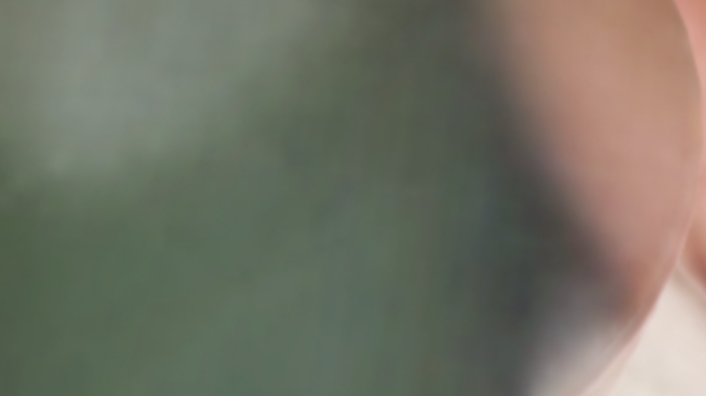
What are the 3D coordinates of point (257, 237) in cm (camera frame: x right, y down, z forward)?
(-2.1, 0.9, 50.8)

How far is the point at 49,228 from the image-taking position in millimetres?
509

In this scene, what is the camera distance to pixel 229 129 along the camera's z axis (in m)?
0.52

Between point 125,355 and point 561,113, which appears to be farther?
point 561,113

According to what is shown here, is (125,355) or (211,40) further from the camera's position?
(211,40)

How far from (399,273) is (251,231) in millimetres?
34

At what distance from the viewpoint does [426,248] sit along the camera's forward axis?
50.9 centimetres

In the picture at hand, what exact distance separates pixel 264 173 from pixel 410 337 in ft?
0.17

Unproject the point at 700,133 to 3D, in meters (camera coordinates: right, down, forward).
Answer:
(0.081, -0.015, 0.537)

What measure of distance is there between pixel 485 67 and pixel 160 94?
76 mm

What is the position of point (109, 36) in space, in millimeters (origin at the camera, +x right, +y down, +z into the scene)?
(-57, -38, 539)

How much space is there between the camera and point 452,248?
0.51 metres

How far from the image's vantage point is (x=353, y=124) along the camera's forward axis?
52.6 cm

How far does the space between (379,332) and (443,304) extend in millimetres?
16

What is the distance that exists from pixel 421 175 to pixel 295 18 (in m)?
0.05

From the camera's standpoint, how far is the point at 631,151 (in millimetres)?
527

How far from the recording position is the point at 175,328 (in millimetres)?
495

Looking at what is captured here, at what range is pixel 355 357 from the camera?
49.3 cm

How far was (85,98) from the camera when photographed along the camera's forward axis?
1.735ft

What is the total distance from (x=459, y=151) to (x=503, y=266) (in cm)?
3.2

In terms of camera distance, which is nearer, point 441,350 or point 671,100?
point 441,350
